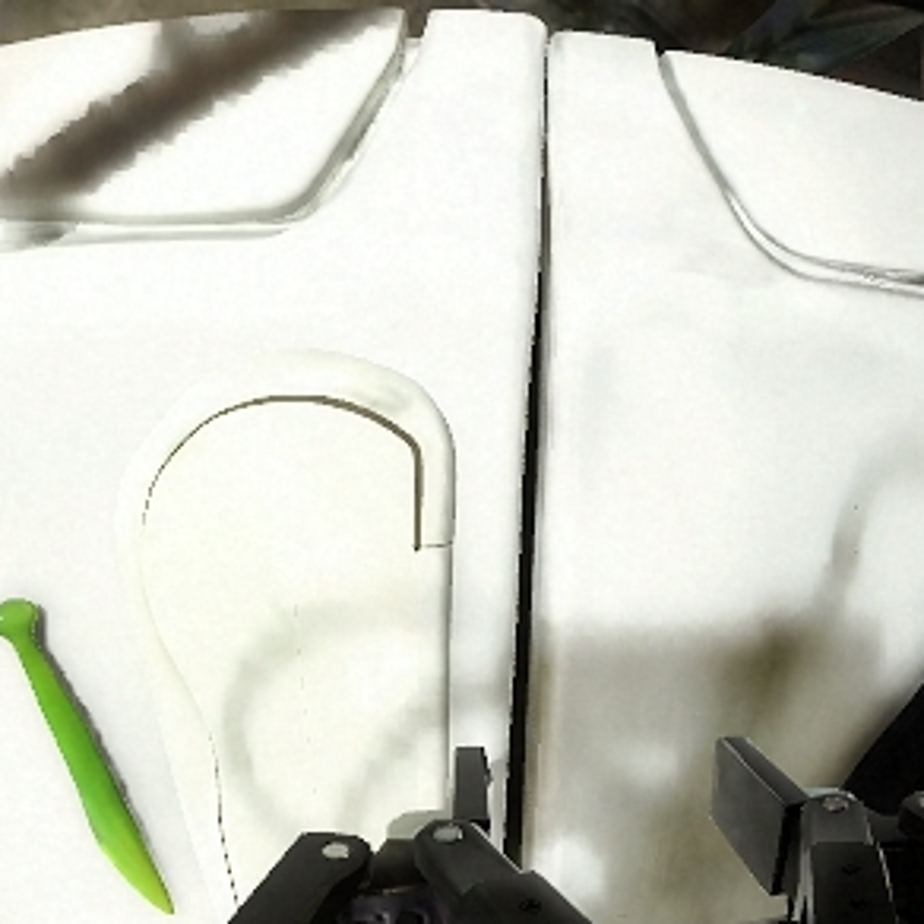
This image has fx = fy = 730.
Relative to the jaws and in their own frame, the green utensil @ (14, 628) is 21.9 cm to the left, 0.8 cm up and 10.1 cm forward.
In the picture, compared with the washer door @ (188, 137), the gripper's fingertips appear lower.
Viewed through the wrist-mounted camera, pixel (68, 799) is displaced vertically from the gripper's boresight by 8.7 cm down.
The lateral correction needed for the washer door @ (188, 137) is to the left.
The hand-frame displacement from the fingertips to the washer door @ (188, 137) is 14.8 cm to the left, 20.8 cm up and 12.1 cm forward.
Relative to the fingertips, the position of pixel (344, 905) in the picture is lower.
